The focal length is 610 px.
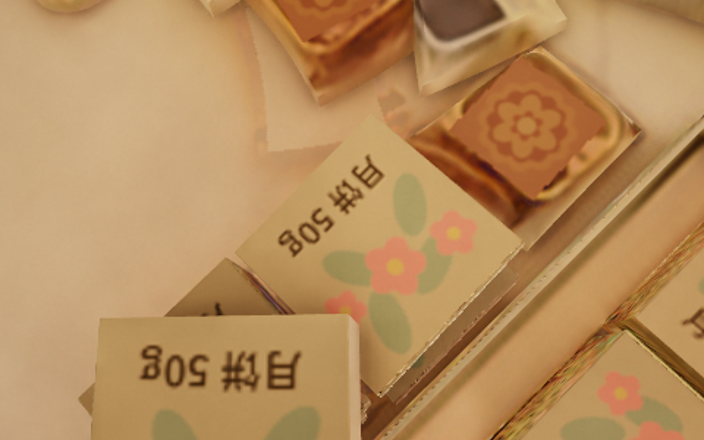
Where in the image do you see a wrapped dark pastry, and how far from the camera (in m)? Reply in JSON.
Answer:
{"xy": [496, 11], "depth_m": 0.360}

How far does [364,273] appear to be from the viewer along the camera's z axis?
257 millimetres

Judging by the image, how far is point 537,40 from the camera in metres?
0.383

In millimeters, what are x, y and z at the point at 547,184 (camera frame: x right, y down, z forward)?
(102, -19, 326)

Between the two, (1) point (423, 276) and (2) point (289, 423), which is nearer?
(2) point (289, 423)

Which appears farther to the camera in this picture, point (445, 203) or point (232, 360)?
point (445, 203)

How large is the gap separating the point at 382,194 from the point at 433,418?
0.124 meters

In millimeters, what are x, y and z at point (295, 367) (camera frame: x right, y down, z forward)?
(-18, 48, 199)

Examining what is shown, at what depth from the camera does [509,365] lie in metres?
0.314

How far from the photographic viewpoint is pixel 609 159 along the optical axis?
0.343 meters

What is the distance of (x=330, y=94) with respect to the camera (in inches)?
15.05

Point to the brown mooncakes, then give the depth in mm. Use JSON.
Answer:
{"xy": [333, 35], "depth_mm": 365}

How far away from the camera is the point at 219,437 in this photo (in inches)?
7.69

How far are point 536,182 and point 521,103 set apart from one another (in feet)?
0.149

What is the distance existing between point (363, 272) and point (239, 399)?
81mm

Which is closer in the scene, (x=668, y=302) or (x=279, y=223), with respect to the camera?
(x=279, y=223)

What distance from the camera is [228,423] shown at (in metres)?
0.196

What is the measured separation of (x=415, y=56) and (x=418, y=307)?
0.633 feet

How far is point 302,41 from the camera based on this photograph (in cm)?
36.5
